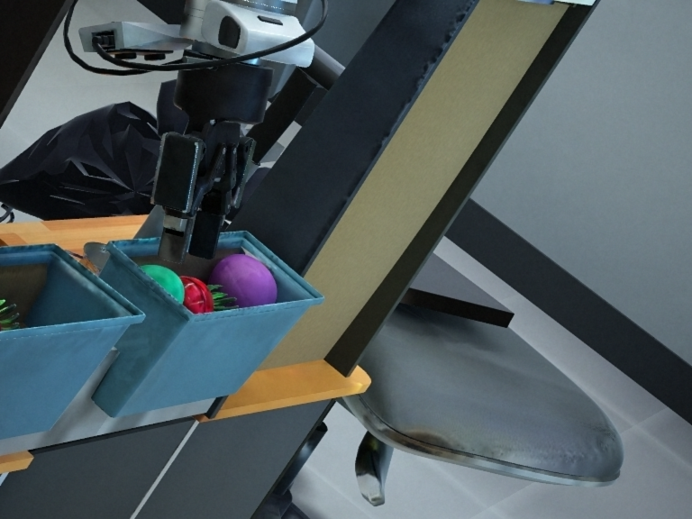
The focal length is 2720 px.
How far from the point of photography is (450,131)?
264.0 centimetres

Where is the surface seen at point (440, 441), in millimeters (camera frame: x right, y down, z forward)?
(110, 213, 3169)

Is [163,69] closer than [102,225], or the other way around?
[163,69]

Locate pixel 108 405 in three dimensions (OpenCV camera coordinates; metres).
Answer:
(-0.194, 0.120, 2.220)

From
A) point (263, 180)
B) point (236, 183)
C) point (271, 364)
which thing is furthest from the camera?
point (271, 364)

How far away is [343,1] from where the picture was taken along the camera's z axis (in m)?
3.61

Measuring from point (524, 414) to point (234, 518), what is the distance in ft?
1.91

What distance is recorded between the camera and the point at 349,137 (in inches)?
95.63

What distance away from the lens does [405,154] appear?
101.53 inches

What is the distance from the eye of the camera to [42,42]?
5.841 ft

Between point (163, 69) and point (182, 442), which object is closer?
point (163, 69)

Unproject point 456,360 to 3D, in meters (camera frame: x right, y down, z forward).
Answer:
(0.135, 0.124, 3.337)

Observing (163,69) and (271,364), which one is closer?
(163,69)

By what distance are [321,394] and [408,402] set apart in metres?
0.44

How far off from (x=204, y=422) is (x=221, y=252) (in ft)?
0.68

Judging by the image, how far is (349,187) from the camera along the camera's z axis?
243.1cm

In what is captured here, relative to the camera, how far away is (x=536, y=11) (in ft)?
8.63

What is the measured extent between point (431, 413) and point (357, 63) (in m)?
0.82

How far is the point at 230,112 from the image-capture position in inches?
85.61

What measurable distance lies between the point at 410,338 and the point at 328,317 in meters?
0.60

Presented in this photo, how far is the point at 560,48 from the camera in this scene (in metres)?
2.70

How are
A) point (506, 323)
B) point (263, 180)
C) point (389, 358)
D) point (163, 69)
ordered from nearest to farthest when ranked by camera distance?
1. point (163, 69)
2. point (263, 180)
3. point (389, 358)
4. point (506, 323)
